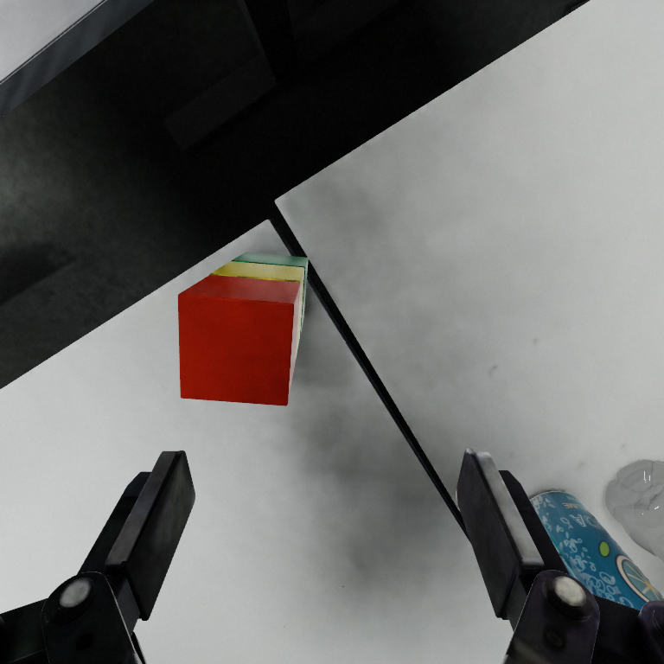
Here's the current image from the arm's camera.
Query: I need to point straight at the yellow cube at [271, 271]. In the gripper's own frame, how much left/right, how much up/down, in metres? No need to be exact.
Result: Left by 0.03 metres / up by 0.02 metres.
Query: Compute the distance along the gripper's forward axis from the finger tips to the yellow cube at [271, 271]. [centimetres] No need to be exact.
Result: 12 centimetres.
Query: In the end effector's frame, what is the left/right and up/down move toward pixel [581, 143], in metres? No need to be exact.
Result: Right by 0.18 metres / up by 0.09 metres.
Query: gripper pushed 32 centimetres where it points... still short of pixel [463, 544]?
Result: No.
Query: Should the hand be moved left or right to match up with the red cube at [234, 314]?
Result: Left.
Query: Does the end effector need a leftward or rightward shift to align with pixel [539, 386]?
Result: Right.
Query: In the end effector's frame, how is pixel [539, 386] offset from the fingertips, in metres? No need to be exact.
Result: Right by 0.19 metres / down by 0.11 metres / forward by 0.19 metres.
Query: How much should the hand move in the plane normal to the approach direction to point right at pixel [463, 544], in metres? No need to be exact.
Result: Right by 0.14 metres / down by 0.28 metres.
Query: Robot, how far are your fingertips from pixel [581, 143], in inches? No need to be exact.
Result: 12 inches.
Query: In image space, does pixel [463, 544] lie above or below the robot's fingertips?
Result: Below.
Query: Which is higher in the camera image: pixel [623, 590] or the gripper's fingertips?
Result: The gripper's fingertips.
